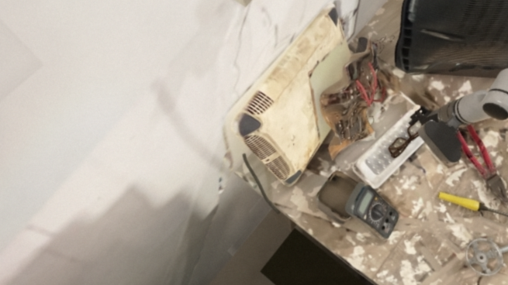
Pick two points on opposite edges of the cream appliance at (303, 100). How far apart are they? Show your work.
True size ≈ 35.2 cm
Edges: (258, 157), (348, 45)
Apparent size = sqrt((348 - 258)^2 + (157 - 45)^2) = 144 px
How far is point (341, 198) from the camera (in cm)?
106.3
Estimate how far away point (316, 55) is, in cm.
100.5
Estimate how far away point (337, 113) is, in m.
1.093
